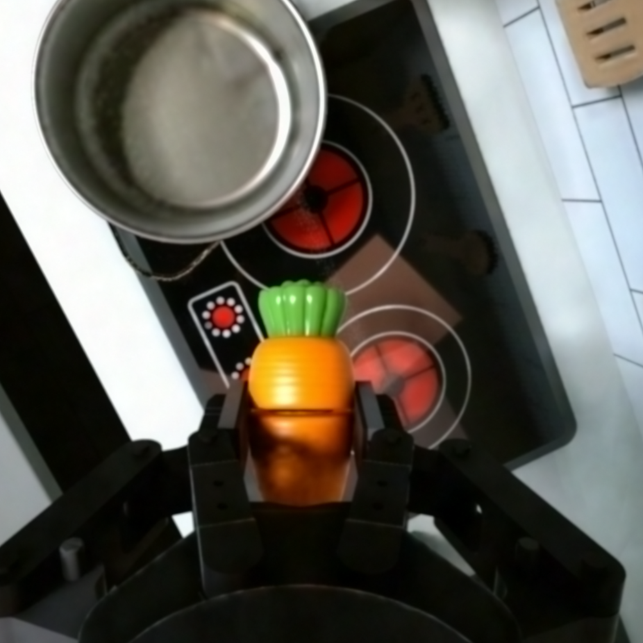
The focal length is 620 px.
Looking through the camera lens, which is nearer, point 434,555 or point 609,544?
point 434,555

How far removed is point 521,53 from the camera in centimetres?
31.4

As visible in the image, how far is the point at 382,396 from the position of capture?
21.4 centimetres

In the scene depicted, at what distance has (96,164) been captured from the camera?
29.3 cm

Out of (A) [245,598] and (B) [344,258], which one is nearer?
(A) [245,598]

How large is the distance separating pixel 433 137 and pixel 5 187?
0.219 metres

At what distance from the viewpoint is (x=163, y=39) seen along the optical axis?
0.950ft

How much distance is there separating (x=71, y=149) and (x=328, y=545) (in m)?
0.216

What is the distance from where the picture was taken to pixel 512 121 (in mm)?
331

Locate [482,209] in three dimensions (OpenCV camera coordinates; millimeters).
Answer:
(87, -61, 334)

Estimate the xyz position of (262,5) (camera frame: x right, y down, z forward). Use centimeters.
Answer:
(-2.6, -14.0, 26.6)

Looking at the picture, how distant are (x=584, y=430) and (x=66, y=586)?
12.74 inches

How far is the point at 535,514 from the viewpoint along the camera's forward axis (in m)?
0.146

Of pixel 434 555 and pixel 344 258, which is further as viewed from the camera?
pixel 344 258

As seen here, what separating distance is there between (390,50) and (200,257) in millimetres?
145

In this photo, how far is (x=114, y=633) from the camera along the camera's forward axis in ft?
0.371

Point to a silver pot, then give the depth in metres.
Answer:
(192,113), 0.299 metres

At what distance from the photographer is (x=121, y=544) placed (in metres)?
0.163
